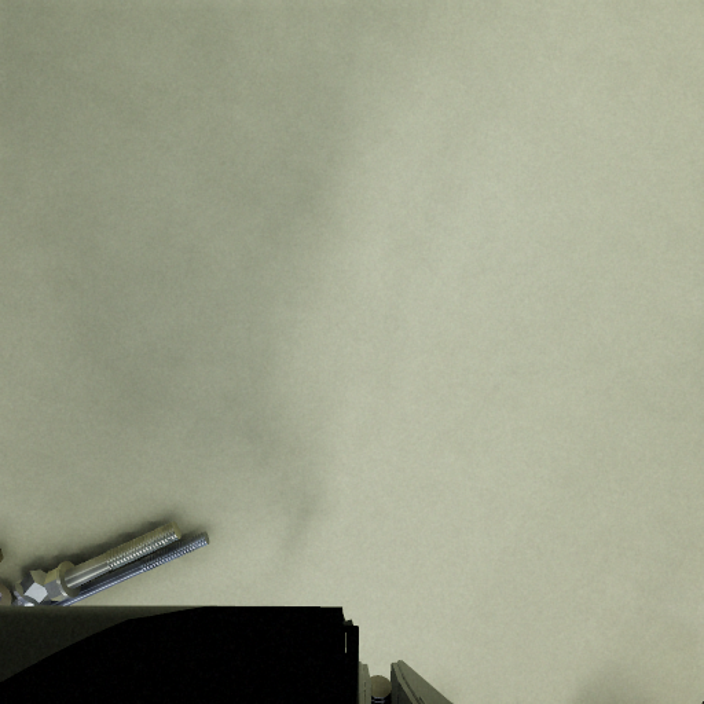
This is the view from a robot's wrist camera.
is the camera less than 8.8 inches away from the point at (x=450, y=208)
Yes
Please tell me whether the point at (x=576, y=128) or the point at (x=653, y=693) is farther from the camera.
The point at (x=653, y=693)
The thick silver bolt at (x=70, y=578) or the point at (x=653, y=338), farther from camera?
The point at (x=653, y=338)
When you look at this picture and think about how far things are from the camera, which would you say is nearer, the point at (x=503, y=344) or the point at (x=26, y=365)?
The point at (x=26, y=365)
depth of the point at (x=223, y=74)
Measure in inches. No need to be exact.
5 inches
